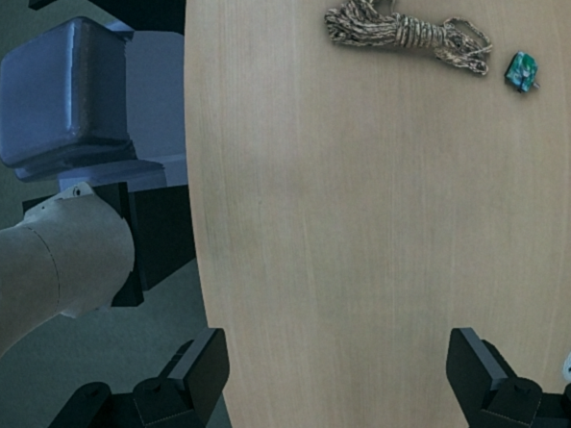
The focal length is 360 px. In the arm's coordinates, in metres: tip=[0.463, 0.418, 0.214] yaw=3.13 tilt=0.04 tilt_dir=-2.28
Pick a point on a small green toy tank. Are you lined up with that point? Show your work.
Small green toy tank: at (519, 76)
Spot straight below the gripper: (332, 225)
Offset right in the picture ~ 0.239 m
Offset up in the picture ~ 0.201 m
Picture right, in the arm's axes = (cos(yaw), sin(yaw)) = (cos(3.13), sin(3.13)) = (-1.000, 0.012)
Picture up, in the arm's axes = (-sin(yaw), cos(yaw)) = (-0.012, -1.000)
Move = offset right * picture right + offset up * picture up = 0.239 * (-1.000, 0.012) + 0.201 * (-0.012, -1.000) = (-0.241, -0.198) m
New position = tip + move = (0.463, 0.418) + (-0.241, -0.198) = (0.222, 0.220) m
Distance to move = sqrt((-0.241)**2 + (-0.198)**2) = 0.312 m
Lined up (within 0.02 m)? 0.312 >= 0.02, so no
